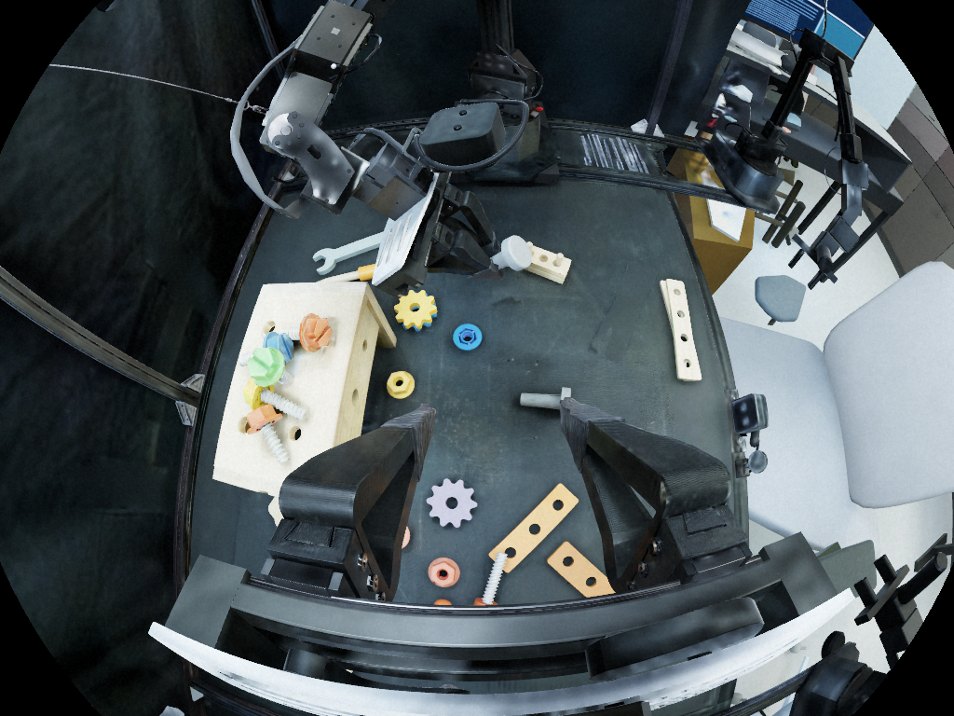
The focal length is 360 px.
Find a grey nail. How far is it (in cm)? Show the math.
Pixel: (516, 247)
Edge pixels: (500, 269), (526, 243)
Apparent size = √((526 - 500)² + (269 - 243)²) = 37 px
Real size ≈ 3.5 cm
Distance = focal length · real size / apparent size = 360 · 3.5 / 37 = 34.1 cm
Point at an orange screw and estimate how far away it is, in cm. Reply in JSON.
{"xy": [319, 336], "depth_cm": 28.1}
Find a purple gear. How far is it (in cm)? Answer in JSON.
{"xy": [464, 508], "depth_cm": 35.1}
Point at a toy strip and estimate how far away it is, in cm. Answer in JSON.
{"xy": [539, 514], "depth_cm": 34.9}
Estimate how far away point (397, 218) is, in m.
0.270
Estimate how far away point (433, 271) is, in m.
0.310
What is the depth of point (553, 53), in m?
0.500
